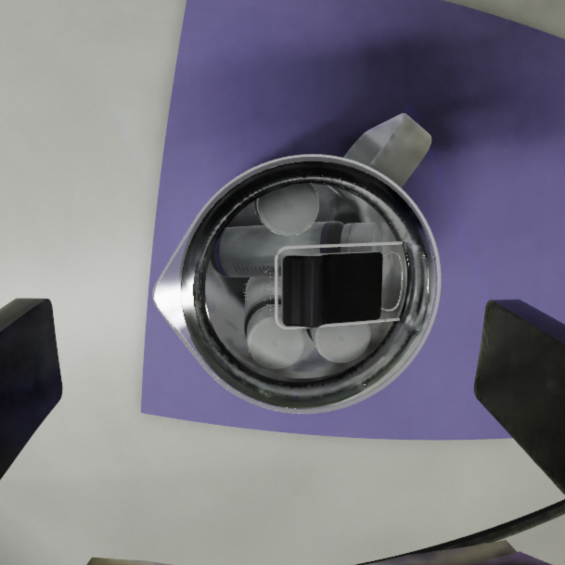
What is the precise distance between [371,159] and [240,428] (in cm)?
17.2

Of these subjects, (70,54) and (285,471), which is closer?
(70,54)

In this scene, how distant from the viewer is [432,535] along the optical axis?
30.9 cm

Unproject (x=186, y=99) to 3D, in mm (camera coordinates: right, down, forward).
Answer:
(-49, -93, 224)

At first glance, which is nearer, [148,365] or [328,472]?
[148,365]

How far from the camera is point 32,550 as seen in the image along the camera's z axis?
298 mm

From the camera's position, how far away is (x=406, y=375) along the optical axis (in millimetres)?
269

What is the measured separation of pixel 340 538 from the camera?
0.303m

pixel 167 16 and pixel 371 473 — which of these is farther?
pixel 371 473

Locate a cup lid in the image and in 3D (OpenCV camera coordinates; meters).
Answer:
(276, 259), at (-0.002, -0.007, 0.150)

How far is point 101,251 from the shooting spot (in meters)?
0.243

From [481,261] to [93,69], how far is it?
0.796 feet

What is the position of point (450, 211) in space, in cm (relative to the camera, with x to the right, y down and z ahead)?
(9.3, -3.7, 24.6)

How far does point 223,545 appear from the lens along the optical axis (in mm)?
299

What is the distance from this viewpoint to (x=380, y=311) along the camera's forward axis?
0.159 metres

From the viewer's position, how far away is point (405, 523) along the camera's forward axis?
30.3 centimetres

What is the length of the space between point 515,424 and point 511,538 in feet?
1.120

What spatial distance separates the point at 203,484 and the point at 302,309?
190 millimetres
